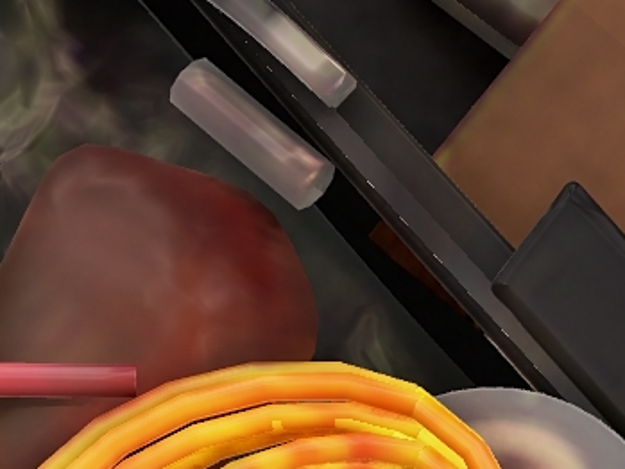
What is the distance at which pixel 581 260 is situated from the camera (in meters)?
0.317

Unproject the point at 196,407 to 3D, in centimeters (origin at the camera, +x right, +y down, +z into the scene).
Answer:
(-1.4, 2.2, 31.3)

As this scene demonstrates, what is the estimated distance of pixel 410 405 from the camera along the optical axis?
0.307 m

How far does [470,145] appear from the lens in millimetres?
370

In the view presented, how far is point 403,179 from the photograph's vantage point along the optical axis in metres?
0.330

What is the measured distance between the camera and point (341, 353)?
1.118 feet

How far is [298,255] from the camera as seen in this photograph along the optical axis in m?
0.346

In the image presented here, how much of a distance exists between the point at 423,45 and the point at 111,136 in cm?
8.3

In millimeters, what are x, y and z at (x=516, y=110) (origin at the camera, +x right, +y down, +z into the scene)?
(30, -18, 368)

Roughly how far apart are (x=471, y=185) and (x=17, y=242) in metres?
0.069

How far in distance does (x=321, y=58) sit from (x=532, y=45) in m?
0.049

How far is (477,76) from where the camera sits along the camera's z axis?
41.4cm

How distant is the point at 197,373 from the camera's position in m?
0.319

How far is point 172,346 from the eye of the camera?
31.8 centimetres

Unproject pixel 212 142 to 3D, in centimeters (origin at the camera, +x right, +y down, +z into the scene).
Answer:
(-1.4, -1.3, 35.2)
